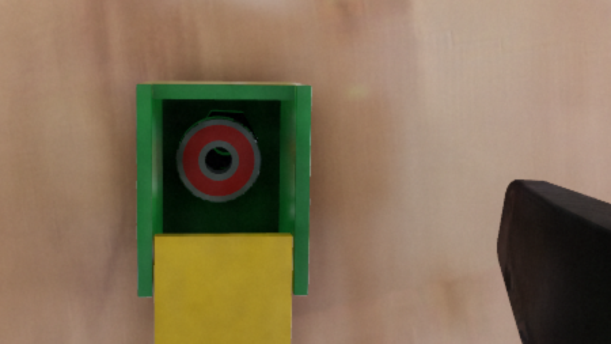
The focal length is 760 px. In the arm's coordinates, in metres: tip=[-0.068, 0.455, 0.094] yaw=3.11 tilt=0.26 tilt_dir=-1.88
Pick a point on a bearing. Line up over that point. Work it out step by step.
Bearing: at (243, 167)
Going straight down, the gripper lands at: (219, 153)
Offset right in the picture ≈ 0.005 m
Offset up in the picture ≈ -0.003 m
Picture right, in the arm's axes = (cos(yaw), sin(yaw)) = (cos(3.11), sin(3.11)) = (-1.000, 0.032)
Picture up, in the arm's axes = (-sin(yaw), cos(yaw)) = (-0.032, -1.000)
Move = offset right × picture right + offset up × picture up = 0.005 × (-1.000, 0.032) + (-0.003) × (-0.032, -1.000) = (-0.005, 0.003) m
Target = tip + move = (-0.068, 0.455) + (-0.005, 0.003) = (-0.073, 0.458) m
Length of the move = √((-0.005)² + 0.003²) = 0.006 m
Lined up before the move (within 0.02 m)? 0.006 < 0.02, so yes
